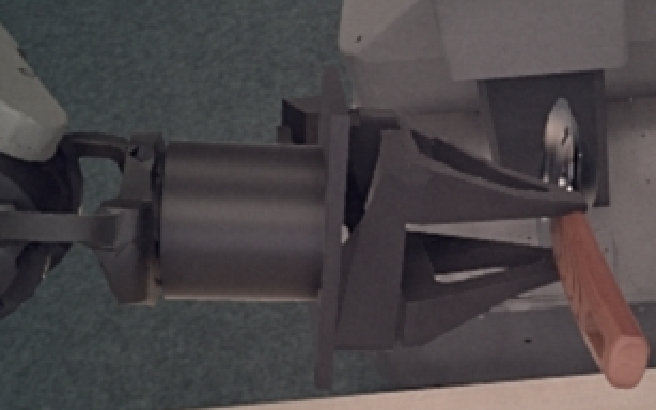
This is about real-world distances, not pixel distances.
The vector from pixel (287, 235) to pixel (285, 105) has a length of 12.1 centimetres.
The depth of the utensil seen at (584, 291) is 31.7 centimetres.
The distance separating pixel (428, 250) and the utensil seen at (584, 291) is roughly 9.4 centimetres.
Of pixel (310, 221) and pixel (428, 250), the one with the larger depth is pixel (428, 250).
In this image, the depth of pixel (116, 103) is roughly 173.9 centimetres.
